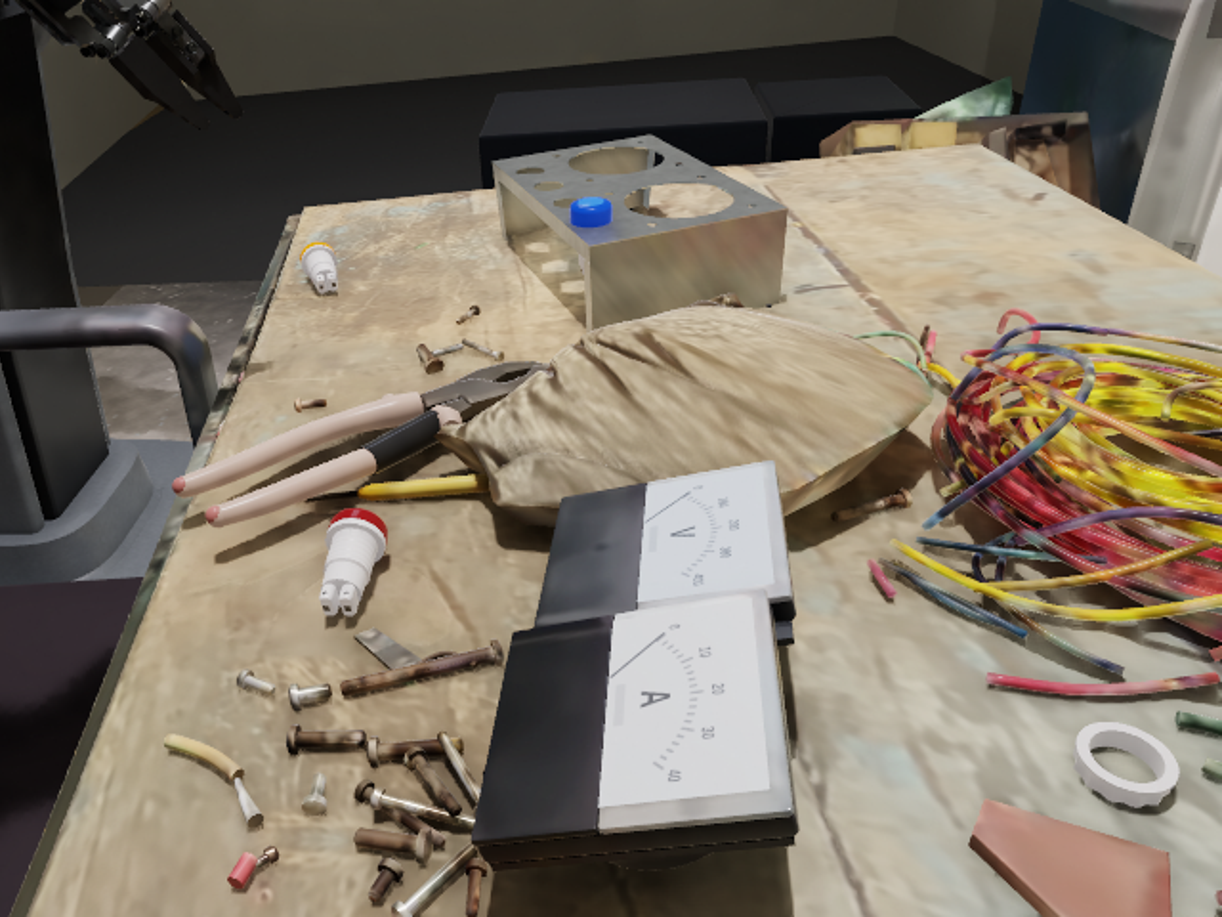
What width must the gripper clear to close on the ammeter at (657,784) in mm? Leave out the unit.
89
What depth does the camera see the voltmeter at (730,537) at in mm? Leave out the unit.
348
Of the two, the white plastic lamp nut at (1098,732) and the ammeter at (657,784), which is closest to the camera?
ammeter
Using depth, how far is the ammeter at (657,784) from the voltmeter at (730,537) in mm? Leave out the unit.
112
